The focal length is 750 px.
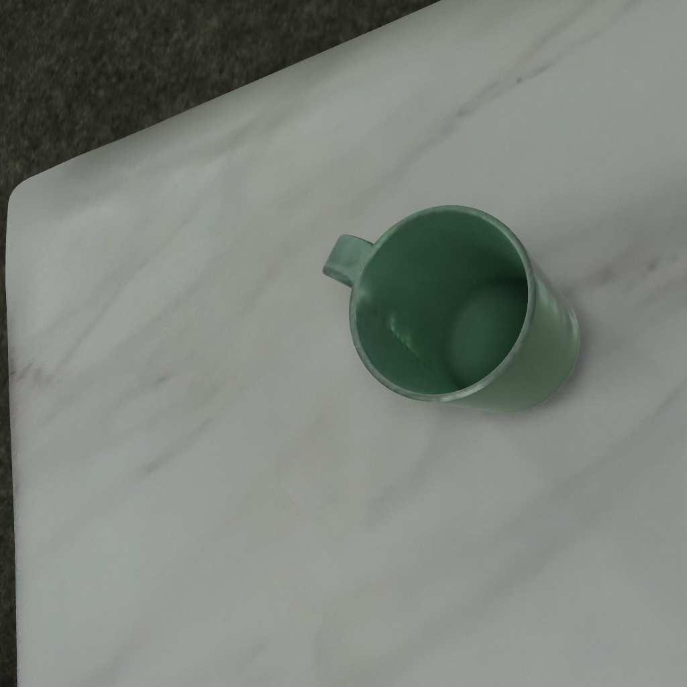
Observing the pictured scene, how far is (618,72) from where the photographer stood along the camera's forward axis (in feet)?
1.39

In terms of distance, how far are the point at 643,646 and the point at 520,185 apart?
0.25m

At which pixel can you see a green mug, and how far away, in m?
(418, 300), 0.401 m

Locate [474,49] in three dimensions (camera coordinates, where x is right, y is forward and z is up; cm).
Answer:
(8.2, 47.2, 18.4)

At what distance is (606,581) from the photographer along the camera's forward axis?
0.38 metres

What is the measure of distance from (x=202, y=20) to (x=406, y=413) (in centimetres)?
146.2

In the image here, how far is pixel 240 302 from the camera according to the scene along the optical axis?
527 mm

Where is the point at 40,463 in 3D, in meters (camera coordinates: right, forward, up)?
(-0.241, 0.598, -0.095)

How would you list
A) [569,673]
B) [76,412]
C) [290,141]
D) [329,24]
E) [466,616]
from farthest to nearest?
[329,24], [76,412], [290,141], [466,616], [569,673]

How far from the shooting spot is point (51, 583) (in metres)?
0.57

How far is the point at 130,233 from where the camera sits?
595mm

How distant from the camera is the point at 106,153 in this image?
643mm

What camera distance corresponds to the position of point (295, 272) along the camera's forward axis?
1.668 feet

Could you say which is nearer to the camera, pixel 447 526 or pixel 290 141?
pixel 447 526

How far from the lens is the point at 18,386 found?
628 millimetres

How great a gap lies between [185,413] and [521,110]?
0.30 m

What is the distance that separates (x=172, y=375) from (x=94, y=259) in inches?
5.34
